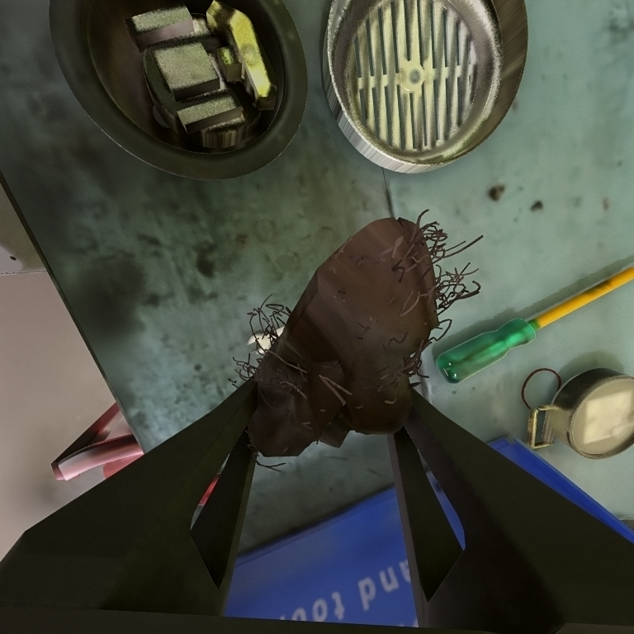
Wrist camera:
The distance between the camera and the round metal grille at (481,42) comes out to 173mm.
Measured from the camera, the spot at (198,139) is 153mm away.
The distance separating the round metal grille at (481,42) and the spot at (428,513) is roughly 258mm.
